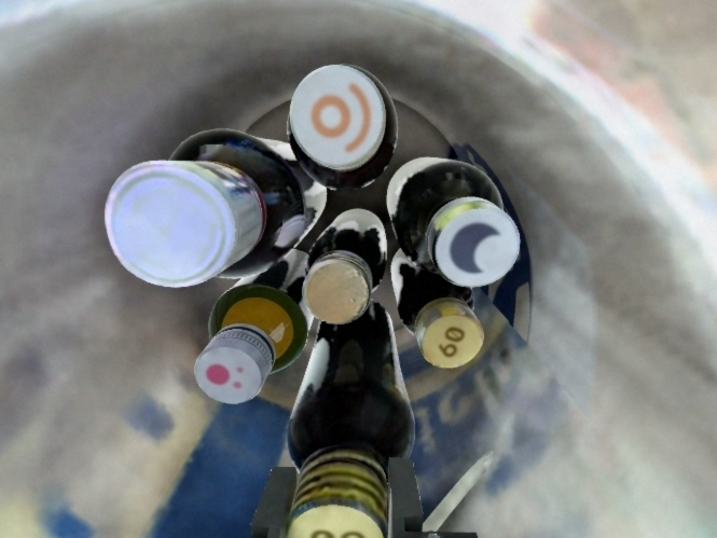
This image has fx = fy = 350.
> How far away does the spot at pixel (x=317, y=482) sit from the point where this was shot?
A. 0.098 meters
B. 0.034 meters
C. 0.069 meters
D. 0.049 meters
A.
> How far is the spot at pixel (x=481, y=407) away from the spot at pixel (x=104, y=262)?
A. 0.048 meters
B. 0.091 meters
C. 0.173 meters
C.
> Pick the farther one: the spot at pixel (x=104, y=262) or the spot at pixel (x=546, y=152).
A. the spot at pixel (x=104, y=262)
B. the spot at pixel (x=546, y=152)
A.
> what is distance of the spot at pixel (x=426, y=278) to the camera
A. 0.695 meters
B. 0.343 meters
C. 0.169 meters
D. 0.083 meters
C.
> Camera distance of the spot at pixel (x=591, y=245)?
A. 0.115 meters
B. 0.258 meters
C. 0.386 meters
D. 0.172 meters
A.
